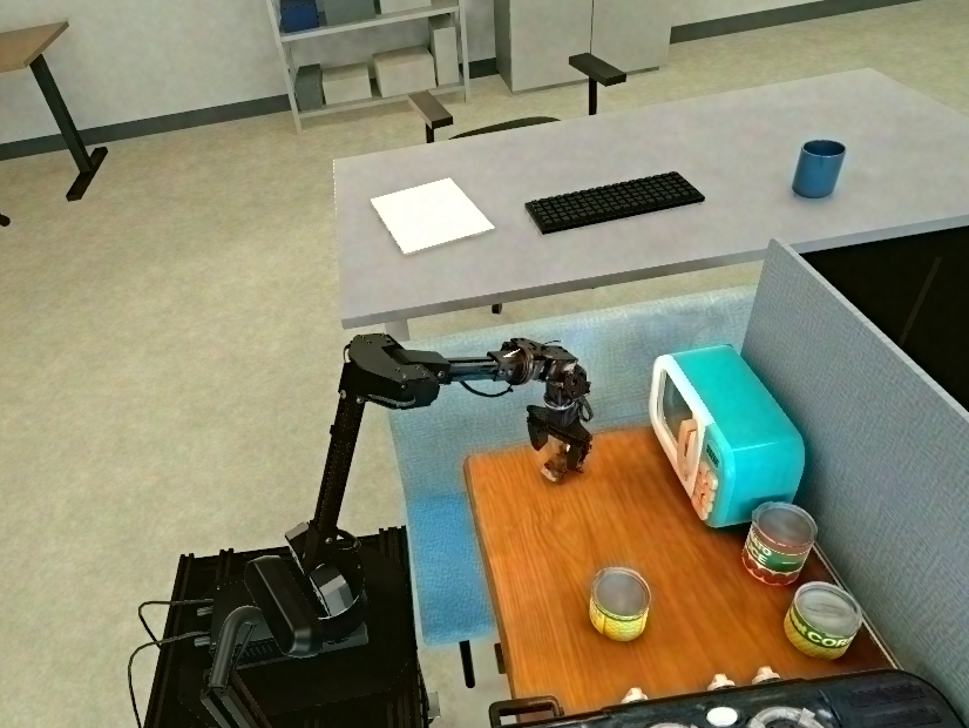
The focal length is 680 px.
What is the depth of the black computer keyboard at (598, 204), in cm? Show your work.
True size ≈ 36.1 cm
Endpoints: (532, 218), (693, 185)
Size in pixels = √((693 - 532)² + (218 - 185)²) = 164 px
Distance from the camera = focal length · true size / size in pixels = 680 · 36.1 / 164 = 149.7 cm
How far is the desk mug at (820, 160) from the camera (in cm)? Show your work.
True size ≈ 12.2 cm
Endpoints: (810, 198), (826, 139)
Size in pixels = √((826 - 810)² + (198 - 139)²) = 61 px
Distance from the camera = focal length · true size / size in pixels = 680 · 12.2 / 61 = 136.0 cm
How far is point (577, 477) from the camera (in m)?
1.00
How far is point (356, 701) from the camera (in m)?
0.85
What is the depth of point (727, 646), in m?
0.79
